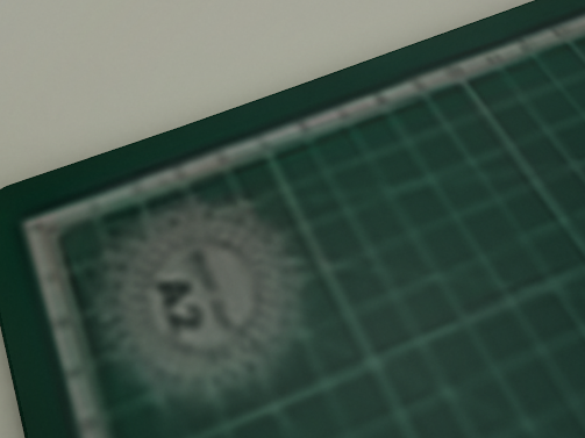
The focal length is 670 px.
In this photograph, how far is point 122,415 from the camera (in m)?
0.128

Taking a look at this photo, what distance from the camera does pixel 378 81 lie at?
0.523 feet

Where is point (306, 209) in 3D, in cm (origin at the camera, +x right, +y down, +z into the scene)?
(0.3, -0.2, 14.5)

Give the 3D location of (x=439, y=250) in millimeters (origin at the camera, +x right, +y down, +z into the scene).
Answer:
(30, 6, 142)

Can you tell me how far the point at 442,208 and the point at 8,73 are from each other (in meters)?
0.111

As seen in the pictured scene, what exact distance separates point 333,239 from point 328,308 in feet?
0.048

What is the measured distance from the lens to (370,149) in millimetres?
152

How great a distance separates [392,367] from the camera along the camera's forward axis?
132mm

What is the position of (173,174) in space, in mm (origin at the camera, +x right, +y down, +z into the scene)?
(-27, -10, 148)

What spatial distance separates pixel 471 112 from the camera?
0.156 metres

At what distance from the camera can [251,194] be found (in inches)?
5.78

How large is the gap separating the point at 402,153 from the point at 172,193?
52 millimetres

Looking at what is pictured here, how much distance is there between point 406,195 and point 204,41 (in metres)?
0.066

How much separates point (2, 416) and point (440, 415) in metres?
0.082

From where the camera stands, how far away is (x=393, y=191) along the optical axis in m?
0.148

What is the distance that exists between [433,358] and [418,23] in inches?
3.36

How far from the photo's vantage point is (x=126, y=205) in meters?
0.145

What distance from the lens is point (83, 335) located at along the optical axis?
134 mm
